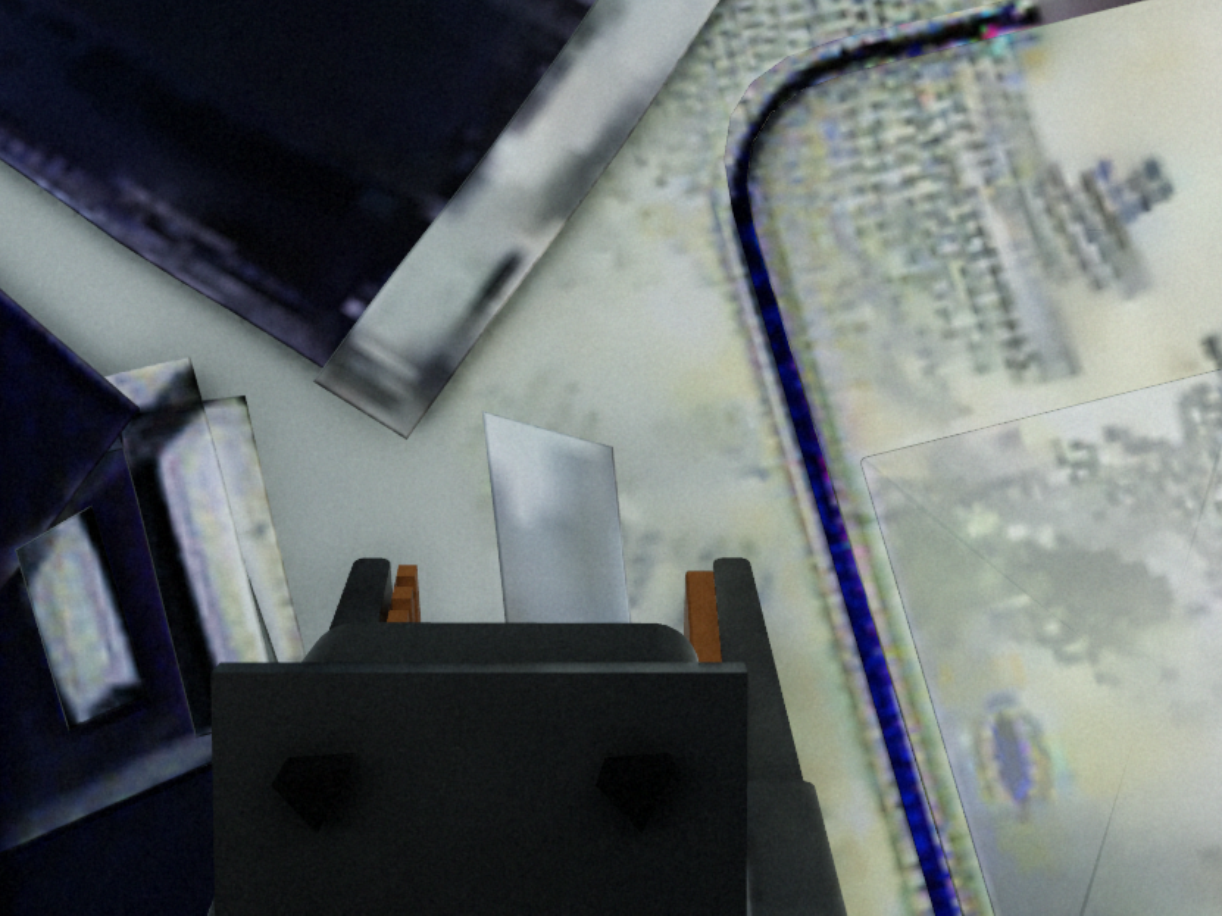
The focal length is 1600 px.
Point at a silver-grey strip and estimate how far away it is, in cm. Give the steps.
Position in the image: (583, 553)
Edges: (495, 523), (619, 510)
Span in the image = sqrt((619 - 495)^2 + (523 - 510)^2) = 125 px
Real span: about 1.5 cm
Depth = focal length * real span / span in the image = 1600 * 1.5 / 125 = 19.2 cm
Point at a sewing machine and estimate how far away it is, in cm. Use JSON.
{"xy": [921, 237], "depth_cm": 20.6}
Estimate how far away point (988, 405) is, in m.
0.200
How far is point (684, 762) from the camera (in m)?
0.081
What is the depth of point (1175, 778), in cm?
18.8
